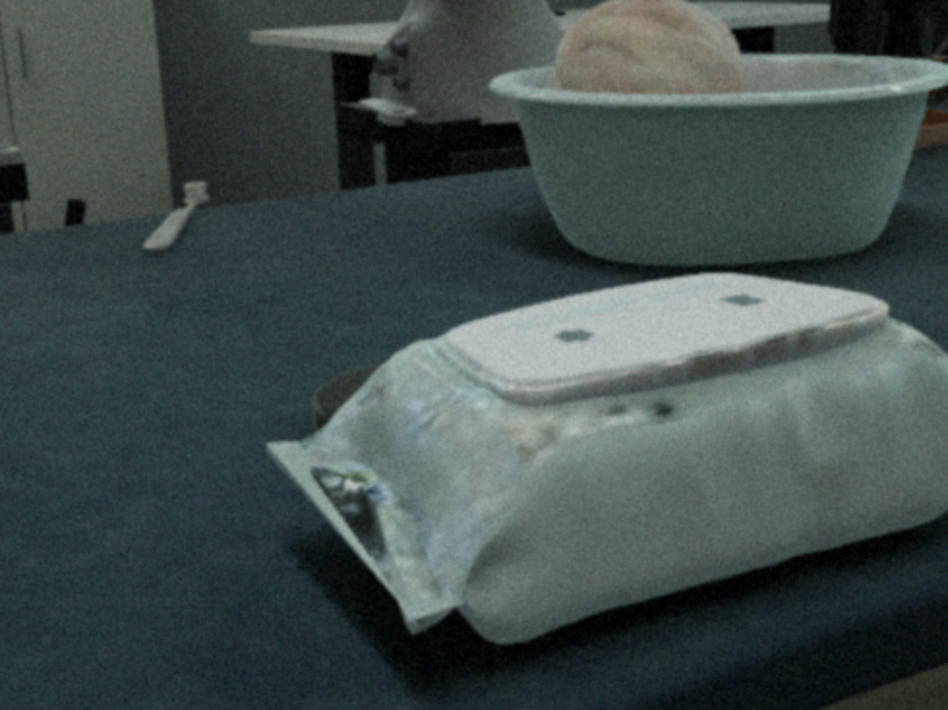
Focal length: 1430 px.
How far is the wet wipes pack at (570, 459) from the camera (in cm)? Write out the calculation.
Physical size ≈ 17.3 cm
Opposite edges: (334, 529), (942, 350)
Size in pixels = sqrt((942 - 334)^2 + (529 - 350)^2) = 634 px
Depth = focal length * physical size / size in pixels = 1430 * 17.3 / 634 = 39.0 cm
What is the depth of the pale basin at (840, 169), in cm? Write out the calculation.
Physical size ≈ 20.3 cm
Opposite edges: (533, 171), (913, 149)
Size in pixels = sqrt((913 - 533)^2 + (171 - 149)^2) = 381 px
Depth = focal length * physical size / size in pixels = 1430 * 20.3 / 381 = 76.2 cm
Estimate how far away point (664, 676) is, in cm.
34.8
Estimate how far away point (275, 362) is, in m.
0.617
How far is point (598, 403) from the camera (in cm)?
35.9
